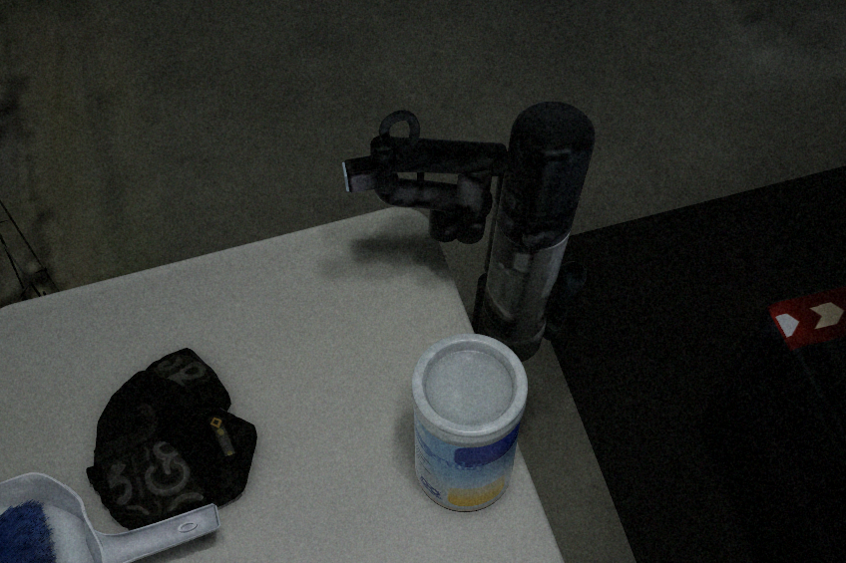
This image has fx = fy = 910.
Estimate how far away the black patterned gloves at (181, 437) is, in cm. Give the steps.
True size ≈ 18.1 cm
Endpoints: (100, 498), (231, 401)
Apparent size = √((231 - 100)² + (498 - 401)²) = 163 px
Depth = focal length × true size / apparent size = 910 × 18.1 / 163 = 101.0 cm
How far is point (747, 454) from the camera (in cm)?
174.7
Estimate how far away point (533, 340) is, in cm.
116.7
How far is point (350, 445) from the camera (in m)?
1.056
